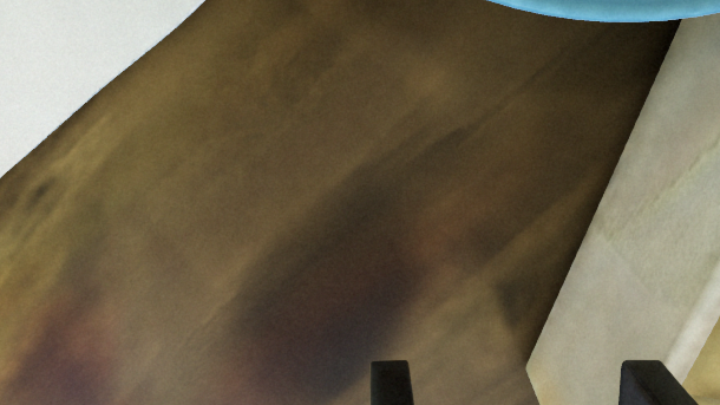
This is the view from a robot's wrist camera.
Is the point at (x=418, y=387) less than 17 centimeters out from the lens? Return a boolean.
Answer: false
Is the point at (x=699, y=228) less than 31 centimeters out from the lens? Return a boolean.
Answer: true
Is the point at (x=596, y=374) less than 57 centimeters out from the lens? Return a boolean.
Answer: true
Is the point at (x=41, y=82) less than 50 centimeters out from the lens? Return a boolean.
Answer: true
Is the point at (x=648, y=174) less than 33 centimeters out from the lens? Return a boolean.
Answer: true
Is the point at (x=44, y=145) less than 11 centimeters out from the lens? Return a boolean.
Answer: false
